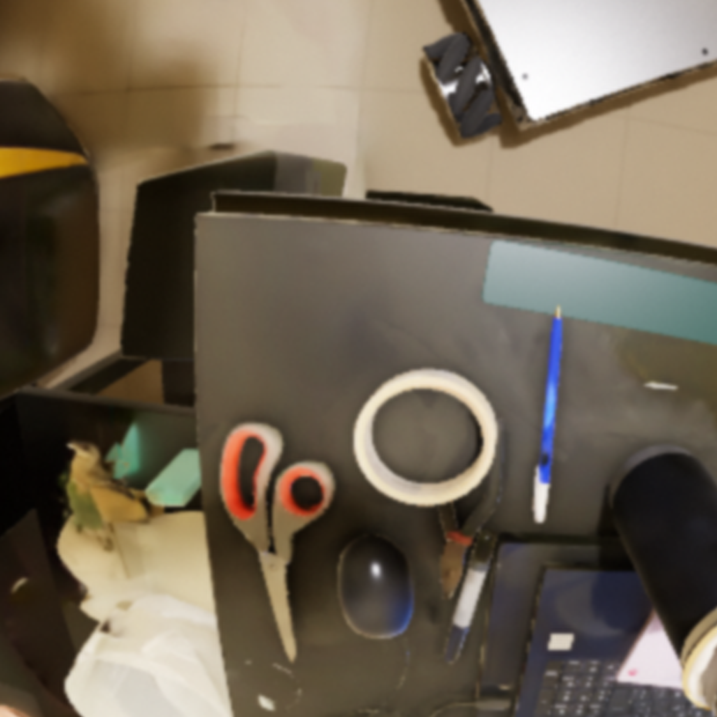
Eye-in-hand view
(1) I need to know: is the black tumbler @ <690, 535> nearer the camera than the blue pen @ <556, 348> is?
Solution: Yes.
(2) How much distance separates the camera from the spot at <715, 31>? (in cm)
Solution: It's about 65.9cm away.
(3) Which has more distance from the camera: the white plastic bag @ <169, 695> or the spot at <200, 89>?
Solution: Looks like the spot at <200, 89>.
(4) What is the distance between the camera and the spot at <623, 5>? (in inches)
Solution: Roughly 26.6in from the viewpoint.
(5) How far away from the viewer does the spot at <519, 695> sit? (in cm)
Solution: 45.0cm from the camera.
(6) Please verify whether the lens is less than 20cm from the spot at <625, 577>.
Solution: No.
